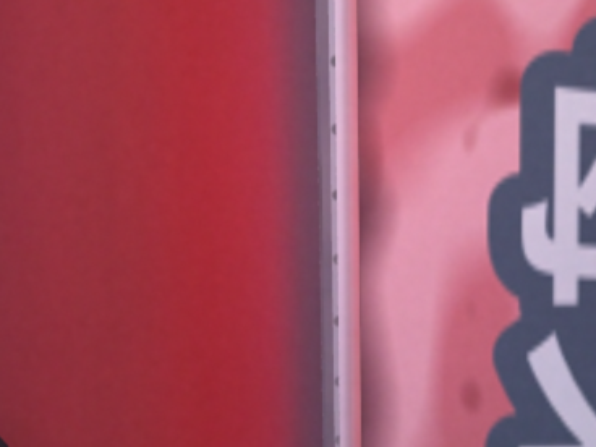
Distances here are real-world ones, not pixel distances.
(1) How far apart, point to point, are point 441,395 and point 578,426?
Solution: 0.3 inches
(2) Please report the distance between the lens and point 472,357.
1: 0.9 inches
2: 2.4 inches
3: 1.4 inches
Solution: 2
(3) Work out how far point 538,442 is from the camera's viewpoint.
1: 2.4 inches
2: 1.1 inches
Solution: 1
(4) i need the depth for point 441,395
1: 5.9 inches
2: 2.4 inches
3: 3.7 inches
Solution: 2
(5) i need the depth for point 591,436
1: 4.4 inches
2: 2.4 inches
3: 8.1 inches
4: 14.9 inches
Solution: 2
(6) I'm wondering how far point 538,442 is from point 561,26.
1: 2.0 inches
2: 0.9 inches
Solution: 2
